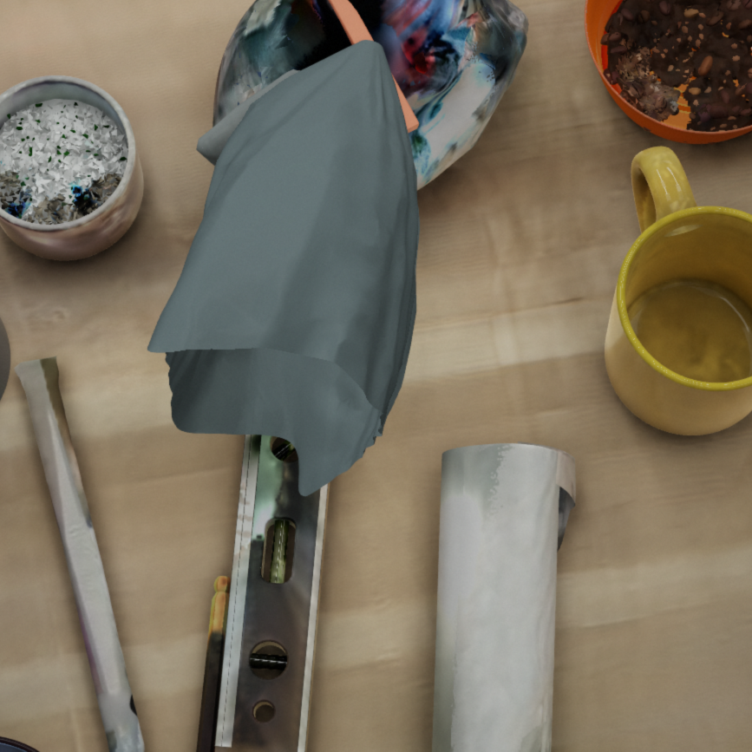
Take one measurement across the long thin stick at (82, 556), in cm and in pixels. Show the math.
True span ≈ 1.6 cm
Edges: (66, 560), (99, 553)
Apparent span = √((99 − 66)² + (560 − 553)²) = 34 px
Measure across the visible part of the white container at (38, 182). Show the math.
True span ≈ 9.2 cm
Edges: (8, 88), (112, 244)
Apparent span = √((112 − 8)² + (244 − 88)²) = 187 px
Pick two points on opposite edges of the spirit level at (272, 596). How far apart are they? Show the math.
True span ≈ 4.3 cm
Edges: (230, 592), (320, 601)
Apparent span = √((320 − 230)² + (601 − 592)²) = 90 px
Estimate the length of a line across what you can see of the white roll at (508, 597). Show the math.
True span ≈ 5.5 cm
Edges: (437, 595), (555, 599)
Apparent span = √((555 − 437)² + (599 − 595)²) = 118 px
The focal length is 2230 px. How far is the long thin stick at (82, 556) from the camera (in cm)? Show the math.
Depth = focal length × true span ÷ apparent span = 2230 × 1.6 ÷ 34 = 104.9 cm
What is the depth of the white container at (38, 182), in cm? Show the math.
Depth = focal length × true span ÷ apparent span = 2230 × 9.2 ÷ 187 = 109.7 cm
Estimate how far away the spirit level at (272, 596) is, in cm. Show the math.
Depth = focal length × true span ÷ apparent span = 2230 × 4.3 ÷ 90 = 106.5 cm
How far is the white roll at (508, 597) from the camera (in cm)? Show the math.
Depth = focal length × true span ÷ apparent span = 2230 × 5.5 ÷ 118 = 103.9 cm
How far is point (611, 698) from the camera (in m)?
1.051
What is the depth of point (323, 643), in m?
1.061
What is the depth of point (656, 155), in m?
1.030
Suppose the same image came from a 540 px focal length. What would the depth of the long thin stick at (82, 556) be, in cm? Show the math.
Depth = focal length × true span ÷ apparent span = 540 × 1.6 ÷ 34 = 25.4 cm
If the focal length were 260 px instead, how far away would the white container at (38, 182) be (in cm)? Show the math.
Depth = focal length × true span ÷ apparent span = 260 × 9.2 ÷ 187 = 12.8 cm
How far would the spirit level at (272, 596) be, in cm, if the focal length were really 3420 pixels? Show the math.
Depth = focal length × true span ÷ apparent span = 3420 × 4.3 ÷ 90 = 163.4 cm
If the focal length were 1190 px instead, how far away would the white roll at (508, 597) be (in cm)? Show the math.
Depth = focal length × true span ÷ apparent span = 1190 × 5.5 ÷ 118 = 55.5 cm
